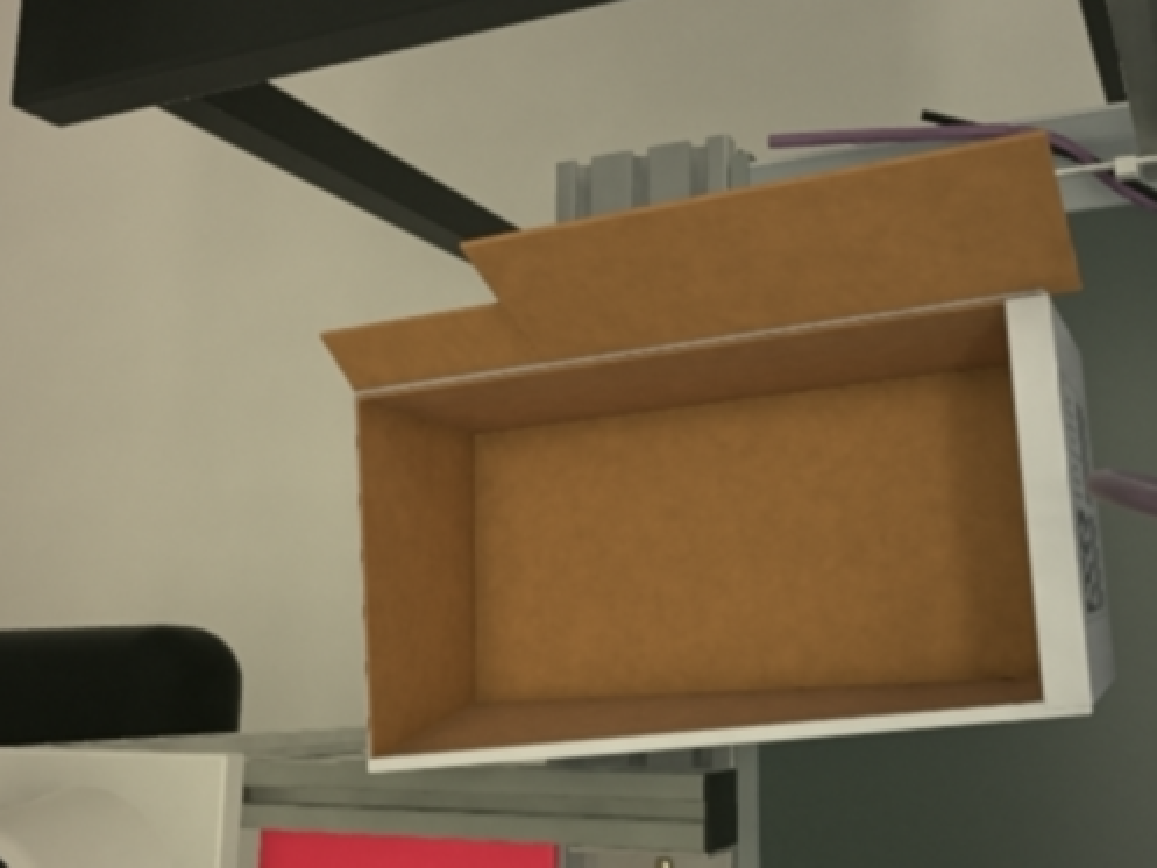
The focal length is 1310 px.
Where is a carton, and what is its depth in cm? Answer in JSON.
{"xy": [797, 478], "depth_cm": 55.0}
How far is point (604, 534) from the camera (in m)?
0.581
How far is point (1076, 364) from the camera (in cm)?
49.6
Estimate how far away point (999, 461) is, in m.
0.519
